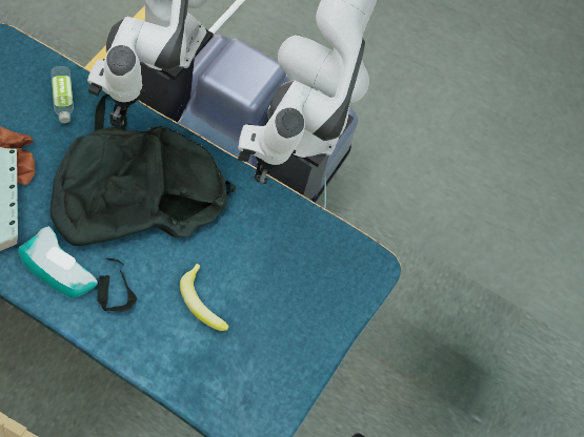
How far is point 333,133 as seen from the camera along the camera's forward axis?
268.2 cm

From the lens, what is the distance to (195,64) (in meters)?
3.77

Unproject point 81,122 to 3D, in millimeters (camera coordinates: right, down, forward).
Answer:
(-599, -274, 3214)

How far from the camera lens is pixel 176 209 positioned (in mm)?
3117

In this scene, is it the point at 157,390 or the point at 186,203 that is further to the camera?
the point at 186,203

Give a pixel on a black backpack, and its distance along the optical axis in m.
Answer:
(142, 196), 3.068 m

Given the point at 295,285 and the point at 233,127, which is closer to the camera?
the point at 295,285

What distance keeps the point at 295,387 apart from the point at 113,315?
1.674 feet

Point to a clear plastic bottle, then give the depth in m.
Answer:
(65, 102), 3.173 m

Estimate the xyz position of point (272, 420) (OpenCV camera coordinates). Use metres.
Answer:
(-0.051, 0.516, 2.872)

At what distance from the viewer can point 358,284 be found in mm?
3091

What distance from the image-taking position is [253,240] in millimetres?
3111

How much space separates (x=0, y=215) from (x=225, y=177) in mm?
631

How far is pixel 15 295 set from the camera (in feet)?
9.63

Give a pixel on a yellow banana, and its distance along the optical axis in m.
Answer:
(193, 300), 2.963 m

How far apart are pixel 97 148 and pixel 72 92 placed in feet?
0.80

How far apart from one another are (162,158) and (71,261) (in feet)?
1.29

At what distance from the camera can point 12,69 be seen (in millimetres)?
3265

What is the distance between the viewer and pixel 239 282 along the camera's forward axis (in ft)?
9.99

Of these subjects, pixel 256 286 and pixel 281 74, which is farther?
pixel 281 74
